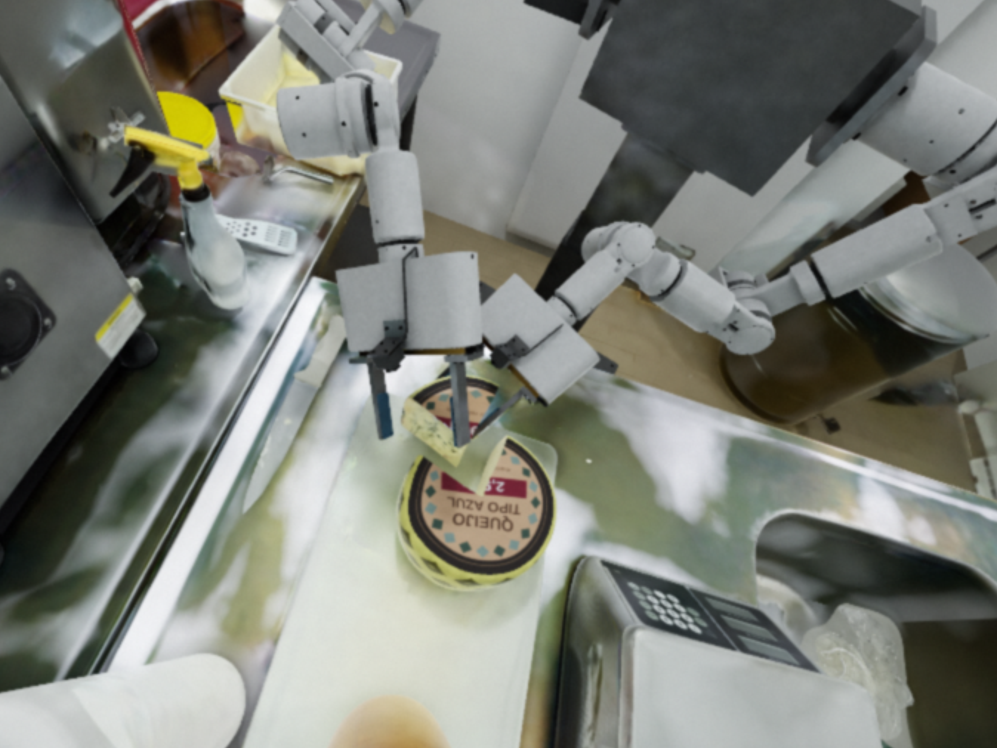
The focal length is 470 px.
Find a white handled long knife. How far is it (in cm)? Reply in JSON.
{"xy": [318, 361], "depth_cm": 71.4}
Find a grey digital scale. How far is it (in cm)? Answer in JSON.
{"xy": [592, 671], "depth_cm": 53.7}
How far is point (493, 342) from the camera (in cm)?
61.5
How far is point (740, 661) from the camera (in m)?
0.50
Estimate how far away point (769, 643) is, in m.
0.58
